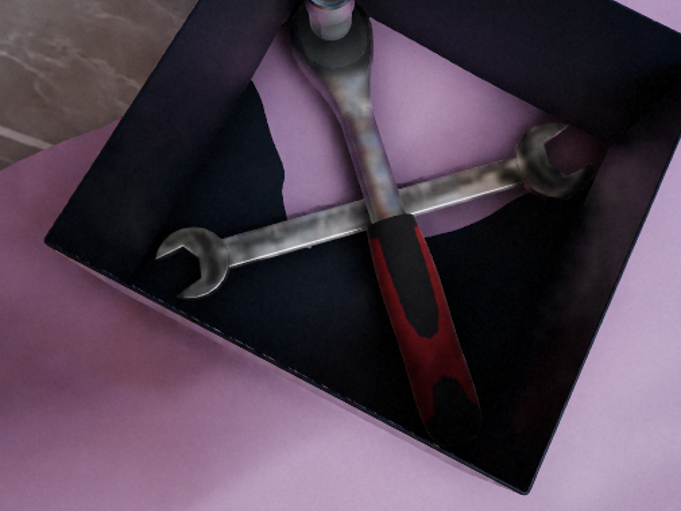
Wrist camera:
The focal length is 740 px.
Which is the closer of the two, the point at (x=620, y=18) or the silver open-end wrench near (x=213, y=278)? Depth-wise, of the point at (x=620, y=18) and the silver open-end wrench near (x=213, y=278), the nearer is the point at (x=620, y=18).
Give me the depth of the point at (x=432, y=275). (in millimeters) From the viewpoint of this photo, the point at (x=432, y=275) is 227 mm away.
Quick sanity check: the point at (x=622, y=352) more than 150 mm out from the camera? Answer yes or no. yes
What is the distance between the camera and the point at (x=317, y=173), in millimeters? Seen from the camera, the point at (x=317, y=173) lies at a depth of 253 mm.
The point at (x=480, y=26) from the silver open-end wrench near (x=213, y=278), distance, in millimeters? The distance of the point at (x=480, y=26) from the silver open-end wrench near (x=213, y=278) is about 117 mm.
